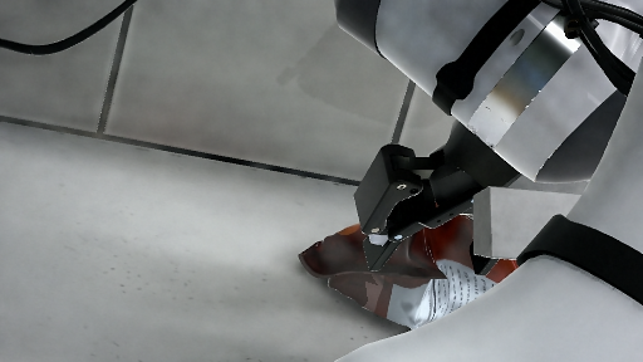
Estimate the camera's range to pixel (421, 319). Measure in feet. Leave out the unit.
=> 5
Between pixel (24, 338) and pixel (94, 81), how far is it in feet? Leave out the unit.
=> 1
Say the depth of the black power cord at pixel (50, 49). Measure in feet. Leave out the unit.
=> 5
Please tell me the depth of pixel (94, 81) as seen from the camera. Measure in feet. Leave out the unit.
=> 5
